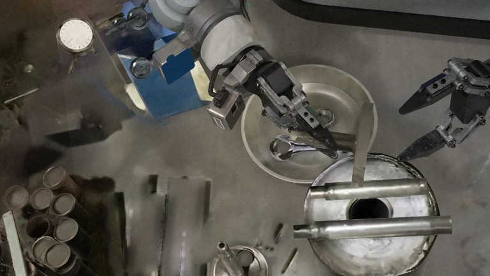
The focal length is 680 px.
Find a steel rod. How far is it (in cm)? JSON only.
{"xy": [341, 193], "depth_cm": 85.3}
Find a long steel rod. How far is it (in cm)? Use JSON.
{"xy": [423, 224], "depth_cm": 81.3}
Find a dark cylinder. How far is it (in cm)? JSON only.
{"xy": [81, 244], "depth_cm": 107.0}
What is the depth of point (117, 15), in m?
1.095
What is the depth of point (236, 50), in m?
0.819
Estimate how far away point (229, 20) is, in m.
0.832
